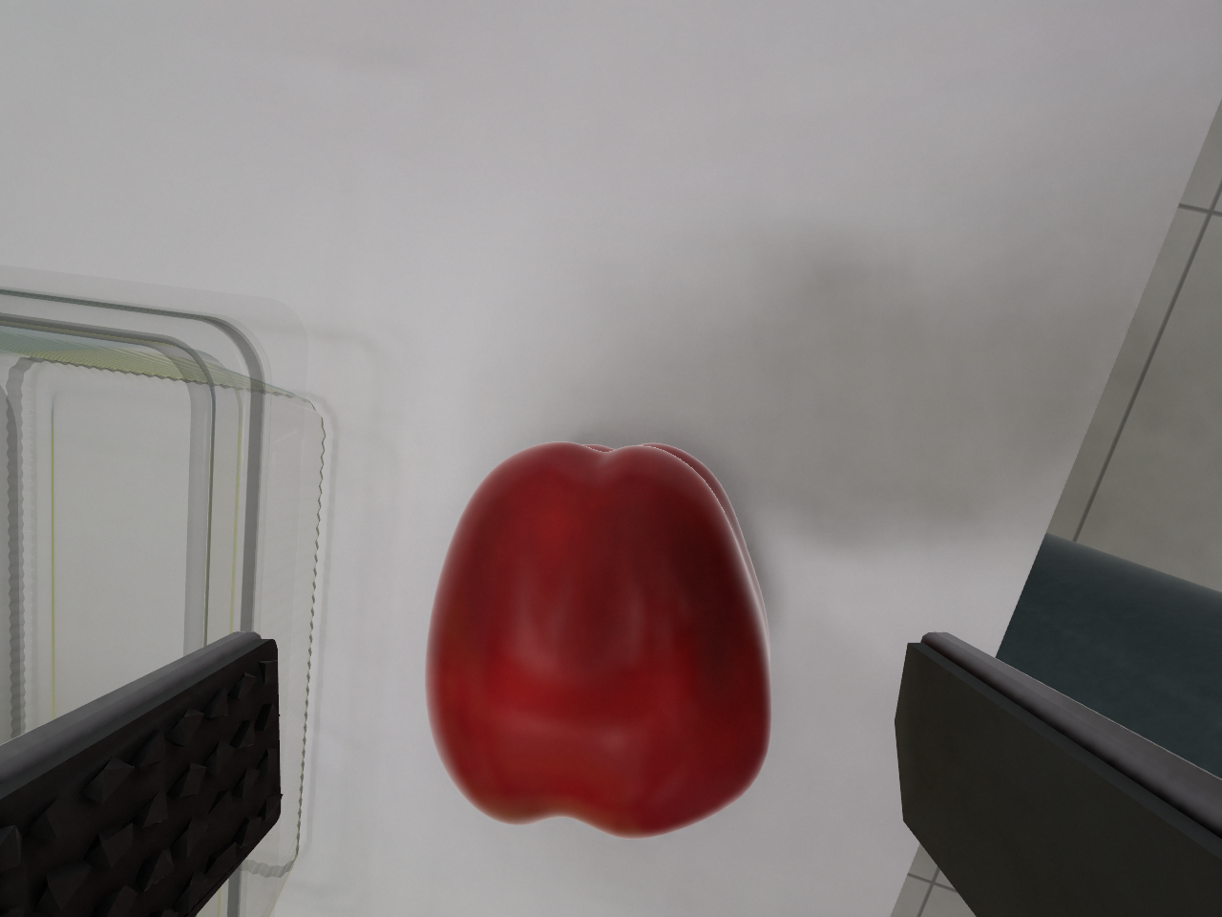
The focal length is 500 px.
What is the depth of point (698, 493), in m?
0.103
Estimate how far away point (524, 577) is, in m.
0.094
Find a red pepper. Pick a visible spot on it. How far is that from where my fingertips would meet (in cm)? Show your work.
Where the fingertips would meet: at (591, 727), depth: about 6.7 cm
Red pepper: at (593, 638), depth: about 8.9 cm
Forward = object depth - fingertip depth = 8.9 - 6.7 = 2.2 cm
Right of the fingertips: about 0.0 cm
Down from the fingertips: about -0.4 cm
Total distance = sqrt(forward^2 + right^2 + down^2) = sqrt(2.2^2 + 0.0^2 + (-0.4)^2) = 2.2 cm
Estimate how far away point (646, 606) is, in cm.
8.9
